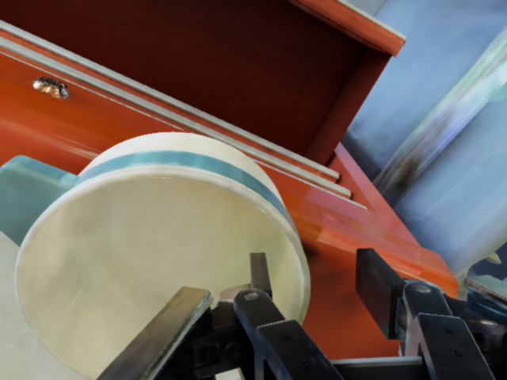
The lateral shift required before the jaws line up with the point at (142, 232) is 3.4 inches left.
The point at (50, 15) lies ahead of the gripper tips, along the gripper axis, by 12.6 inches.
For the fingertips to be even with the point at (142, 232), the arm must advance 1.7 inches.
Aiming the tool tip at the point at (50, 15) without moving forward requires 9.8 inches left and 6.9 inches up.
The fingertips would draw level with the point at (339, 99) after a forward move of 13.6 inches.
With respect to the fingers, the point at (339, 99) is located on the right.
